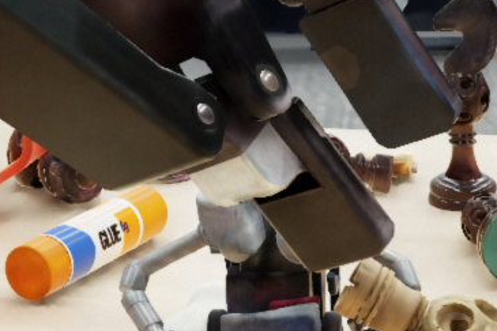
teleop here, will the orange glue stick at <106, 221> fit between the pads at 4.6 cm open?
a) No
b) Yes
b
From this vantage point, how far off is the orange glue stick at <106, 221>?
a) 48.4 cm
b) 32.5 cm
a
